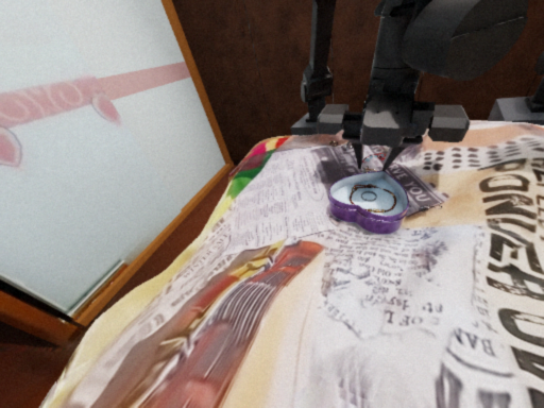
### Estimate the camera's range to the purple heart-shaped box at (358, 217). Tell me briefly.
About 28.2 centimetres.

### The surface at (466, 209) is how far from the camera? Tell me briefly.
The depth is 24.9 centimetres.

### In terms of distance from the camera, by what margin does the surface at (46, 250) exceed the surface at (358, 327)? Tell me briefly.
It's 65.7 centimetres farther away.

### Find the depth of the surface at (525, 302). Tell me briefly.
15.9 centimetres or so.

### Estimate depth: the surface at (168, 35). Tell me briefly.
It's 134.1 centimetres away.

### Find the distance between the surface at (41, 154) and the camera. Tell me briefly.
About 80.4 centimetres from the camera.

